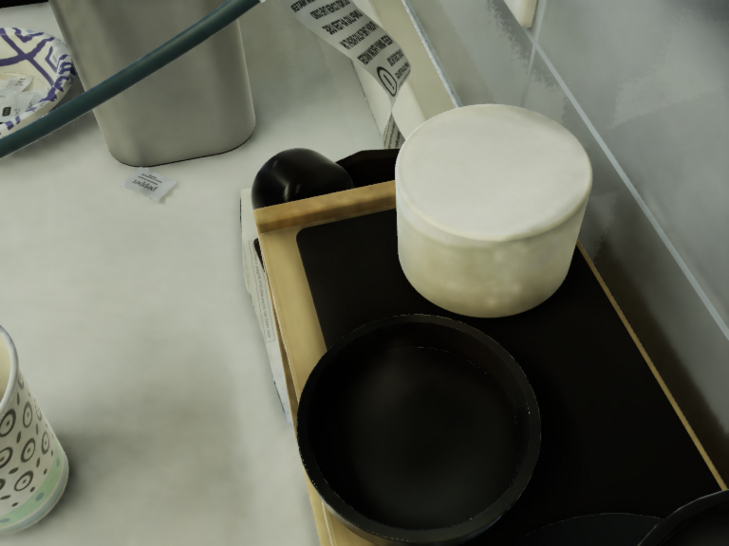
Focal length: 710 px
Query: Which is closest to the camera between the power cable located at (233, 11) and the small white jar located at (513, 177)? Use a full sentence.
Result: Of the power cable located at (233, 11) and the small white jar located at (513, 177), the lower depth value goes to the small white jar.
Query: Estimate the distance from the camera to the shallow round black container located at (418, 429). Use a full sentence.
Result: Seen from the camera, the shallow round black container located at (418, 429) lies at a depth of 21.5 cm.
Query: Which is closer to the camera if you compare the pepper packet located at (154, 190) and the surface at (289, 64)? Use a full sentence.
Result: Of the two, the pepper packet located at (154, 190) and the surface at (289, 64), the one nearest the camera is the pepper packet located at (154, 190).
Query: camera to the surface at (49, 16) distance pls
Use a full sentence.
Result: The image puts the surface at (49, 16) at a depth of 69.7 cm.
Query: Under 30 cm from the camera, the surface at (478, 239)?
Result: Yep
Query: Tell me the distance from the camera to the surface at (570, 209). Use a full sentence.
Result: The surface at (570, 209) lies at roughly 21.4 cm from the camera.
